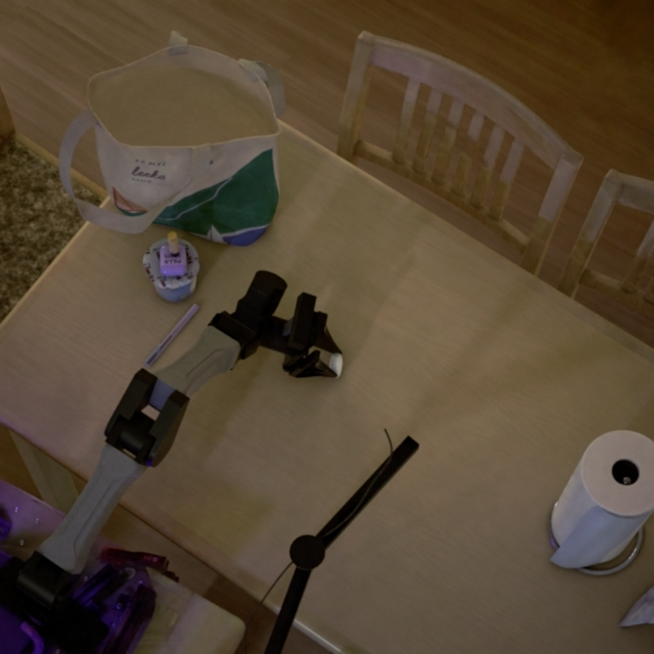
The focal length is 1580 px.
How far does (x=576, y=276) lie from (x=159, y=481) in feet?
3.042

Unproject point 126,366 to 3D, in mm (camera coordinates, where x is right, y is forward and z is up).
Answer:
(-349, 2750, -68)

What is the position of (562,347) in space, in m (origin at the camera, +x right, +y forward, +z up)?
(0.413, 2.781, -0.036)

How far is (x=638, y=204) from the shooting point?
2.830 meters

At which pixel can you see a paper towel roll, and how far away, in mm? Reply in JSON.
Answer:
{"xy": [578, 527], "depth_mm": 2475}

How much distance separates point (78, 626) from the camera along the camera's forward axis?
8.147ft

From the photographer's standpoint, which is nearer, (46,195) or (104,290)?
(104,290)

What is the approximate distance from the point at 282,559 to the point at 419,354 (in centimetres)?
43.7

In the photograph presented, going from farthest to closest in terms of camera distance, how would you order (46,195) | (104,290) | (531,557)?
(46,195) → (104,290) → (531,557)

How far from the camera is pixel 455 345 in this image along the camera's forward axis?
9.116ft

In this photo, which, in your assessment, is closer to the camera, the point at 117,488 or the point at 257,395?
the point at 117,488

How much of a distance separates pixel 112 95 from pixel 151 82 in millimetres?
76

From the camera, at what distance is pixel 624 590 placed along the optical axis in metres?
2.615

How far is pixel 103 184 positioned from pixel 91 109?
1202mm

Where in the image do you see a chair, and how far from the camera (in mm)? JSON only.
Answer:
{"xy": [522, 123], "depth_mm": 2854}

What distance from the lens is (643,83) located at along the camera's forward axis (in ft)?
12.753

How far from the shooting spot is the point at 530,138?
2865 mm

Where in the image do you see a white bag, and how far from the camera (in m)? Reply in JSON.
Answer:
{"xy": [209, 178], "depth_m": 2.666}

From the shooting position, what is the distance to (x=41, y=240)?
3.231 m

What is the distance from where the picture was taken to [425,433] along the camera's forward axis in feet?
8.902
